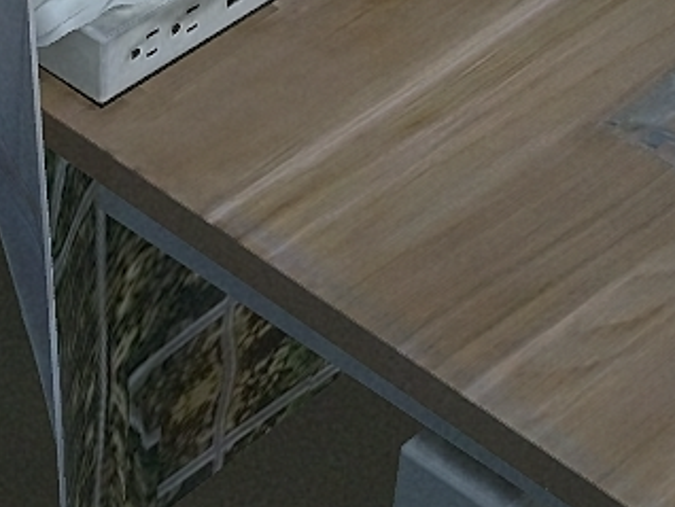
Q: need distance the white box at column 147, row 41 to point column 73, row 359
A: 0.28 m
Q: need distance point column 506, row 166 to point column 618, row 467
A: 0.21 m
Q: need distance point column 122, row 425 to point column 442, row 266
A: 0.48 m
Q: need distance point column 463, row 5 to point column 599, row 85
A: 0.09 m
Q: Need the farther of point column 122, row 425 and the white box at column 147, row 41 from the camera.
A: point column 122, row 425
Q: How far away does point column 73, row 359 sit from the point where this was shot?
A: 1.99 m
